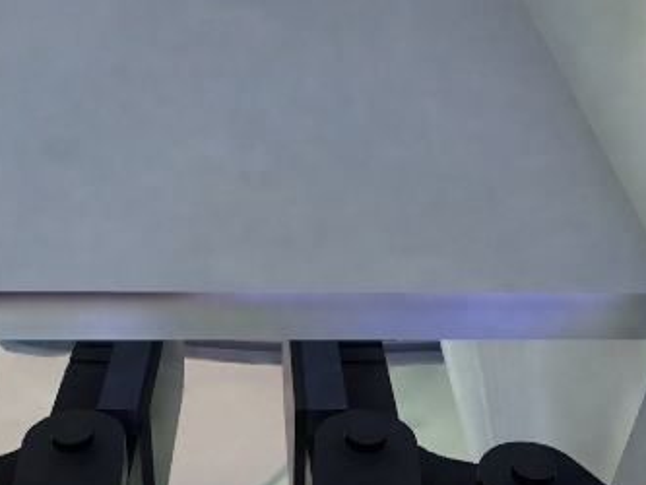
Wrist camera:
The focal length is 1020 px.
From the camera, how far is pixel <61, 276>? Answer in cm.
9.7 cm

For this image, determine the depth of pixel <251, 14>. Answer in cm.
14.2 cm

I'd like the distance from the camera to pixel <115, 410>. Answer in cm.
12.5 cm

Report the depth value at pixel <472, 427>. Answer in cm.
18.9 cm

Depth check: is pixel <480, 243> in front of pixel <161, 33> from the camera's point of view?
Yes

